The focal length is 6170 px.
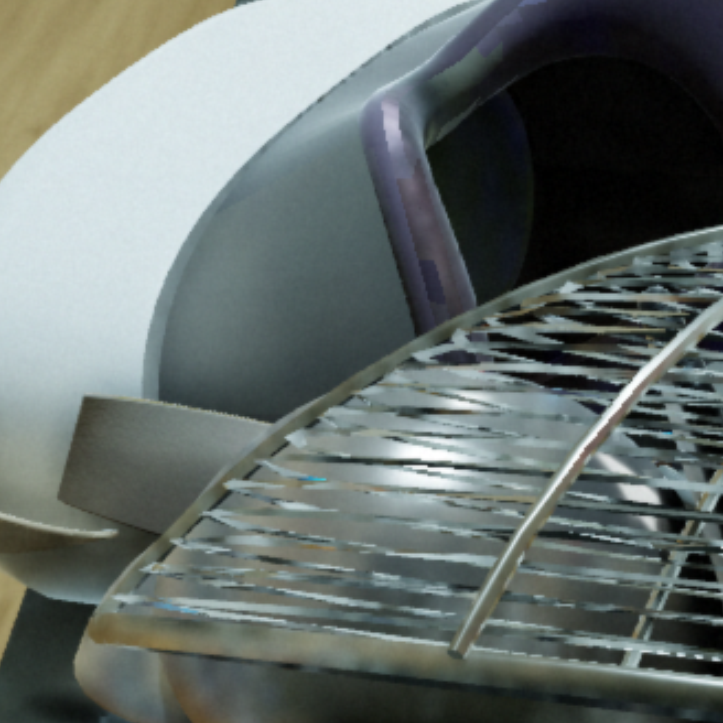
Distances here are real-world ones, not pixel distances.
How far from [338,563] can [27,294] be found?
0.598 metres

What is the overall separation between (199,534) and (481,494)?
0.181 metres

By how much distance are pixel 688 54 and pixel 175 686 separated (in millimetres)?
652

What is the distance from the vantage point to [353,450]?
64.2cm

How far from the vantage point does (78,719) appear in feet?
4.096

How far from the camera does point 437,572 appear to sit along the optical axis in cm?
63.2

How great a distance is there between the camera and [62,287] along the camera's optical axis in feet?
4.018

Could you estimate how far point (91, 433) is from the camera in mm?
1213

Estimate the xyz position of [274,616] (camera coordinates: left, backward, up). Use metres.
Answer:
(0.009, -0.637, -0.026)

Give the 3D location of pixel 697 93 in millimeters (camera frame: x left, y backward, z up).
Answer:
(-70, -1290, 56)

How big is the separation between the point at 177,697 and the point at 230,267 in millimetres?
570

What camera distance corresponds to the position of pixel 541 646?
63.3 cm

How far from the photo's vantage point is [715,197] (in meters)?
1.316

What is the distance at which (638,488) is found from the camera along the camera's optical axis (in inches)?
25.49

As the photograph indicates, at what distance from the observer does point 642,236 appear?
132.8 cm

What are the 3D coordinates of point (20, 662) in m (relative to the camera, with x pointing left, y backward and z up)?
(0.070, -1.267, -0.062)
